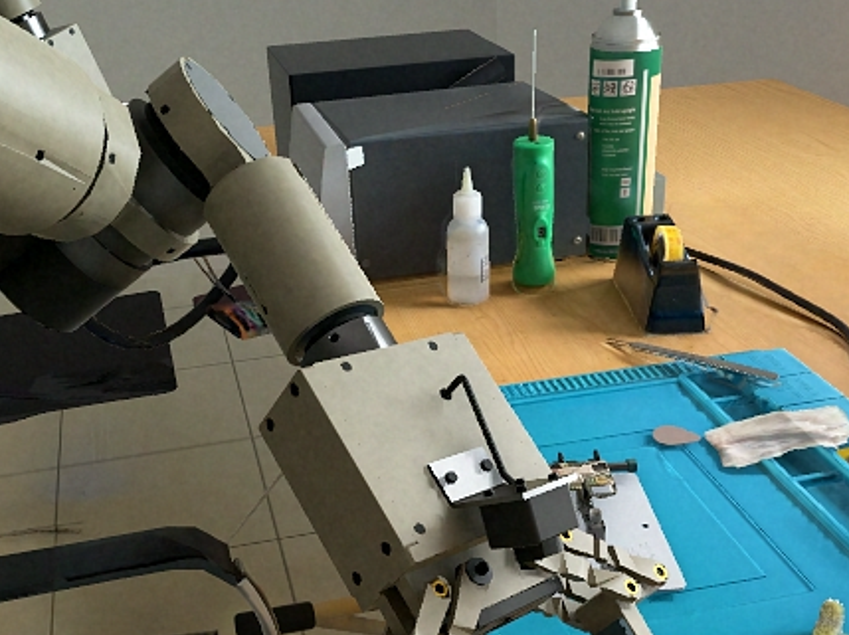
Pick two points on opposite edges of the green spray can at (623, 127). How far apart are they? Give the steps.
Actual size ≈ 5.8 cm
Edges: (592, 126), (656, 129)
Size in the image = √((656 - 592)² + (129 - 126)²) = 64 px
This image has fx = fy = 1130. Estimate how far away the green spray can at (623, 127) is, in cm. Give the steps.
Distance = focal length × actual size / size in the image = 1130 × 5.8 / 64 = 102.4 cm
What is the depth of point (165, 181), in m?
0.449
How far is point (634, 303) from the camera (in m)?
0.941
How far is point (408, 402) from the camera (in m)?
0.409
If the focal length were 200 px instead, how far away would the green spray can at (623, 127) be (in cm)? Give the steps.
Distance = focal length × actual size / size in the image = 200 × 5.8 / 64 = 18.1 cm
